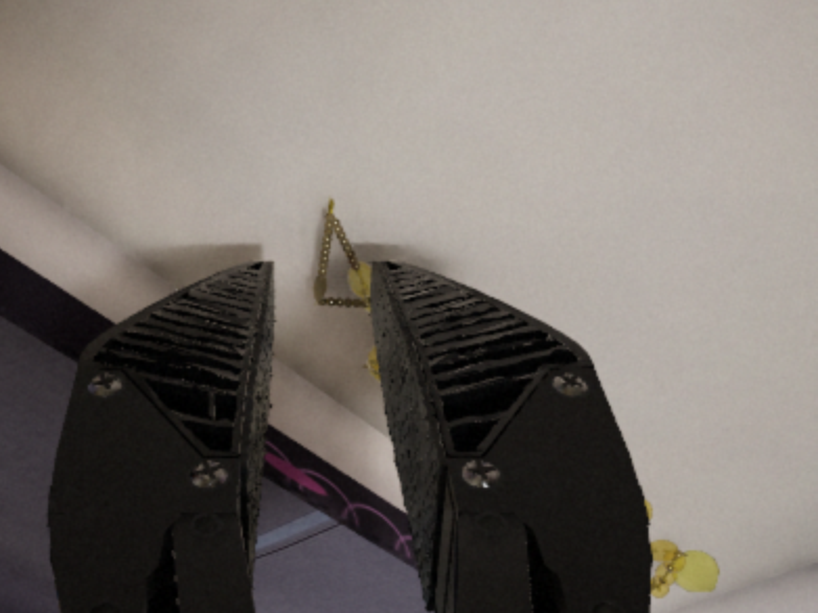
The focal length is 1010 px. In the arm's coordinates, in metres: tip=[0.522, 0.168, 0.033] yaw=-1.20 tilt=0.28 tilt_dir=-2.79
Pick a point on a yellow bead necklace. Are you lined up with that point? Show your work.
Yellow bead necklace: pixel (687, 568)
Going straight down, the gripper lands at: (321, 254)
Gap right in the image ≈ 0.106 m
Gap up in the image ≈ -0.120 m
Image right, in the arm's axes = (cos(yaw), sin(yaw)) = (cos(-1.20), sin(-1.20)) = (0.362, -0.932)
Image up, in the arm's axes = (-sin(yaw), cos(yaw)) = (0.932, 0.362)
Move = gap right · image right + gap up · image up = 0.106 · (0.362, -0.932) + (-0.120) · (0.932, 0.362) = (-0.073, -0.142) m
Goal = tip + move = (0.522, 0.168) + (-0.073, -0.142) = (0.449, 0.026) m
Length of the move = √((-0.073)² + (-0.142)²) = 0.160 m
Lined up (within 0.02 m)? 0.160 ≥ 0.02, so no
